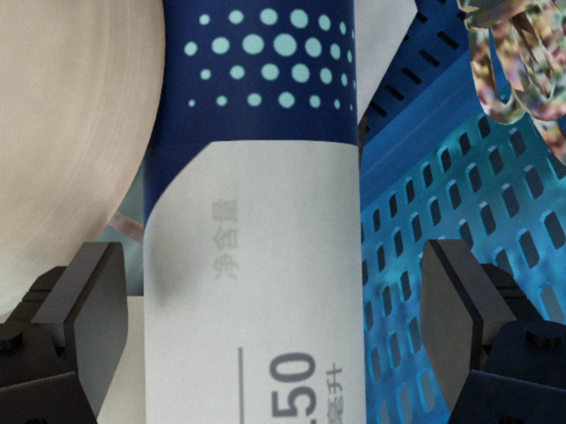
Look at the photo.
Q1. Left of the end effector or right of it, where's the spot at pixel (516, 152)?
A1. Right.

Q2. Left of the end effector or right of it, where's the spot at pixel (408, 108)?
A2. Right.

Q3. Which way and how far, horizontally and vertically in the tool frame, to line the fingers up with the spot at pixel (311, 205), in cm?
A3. Right 0.8 centimeters, up 1.5 centimeters.

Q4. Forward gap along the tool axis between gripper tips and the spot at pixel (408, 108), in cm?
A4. Approx. 9.8 centimeters.

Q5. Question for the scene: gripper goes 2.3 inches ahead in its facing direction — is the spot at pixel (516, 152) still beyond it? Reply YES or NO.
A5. YES.

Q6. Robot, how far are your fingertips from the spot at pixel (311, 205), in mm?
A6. Approx. 18 millimeters.

